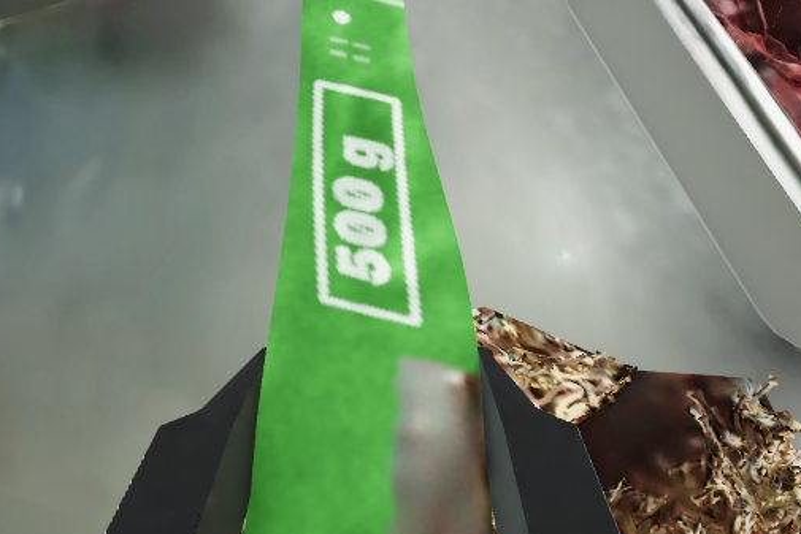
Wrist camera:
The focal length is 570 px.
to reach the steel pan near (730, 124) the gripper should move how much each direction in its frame 14.9cm right, then 1.5cm up, then 14.0cm forward
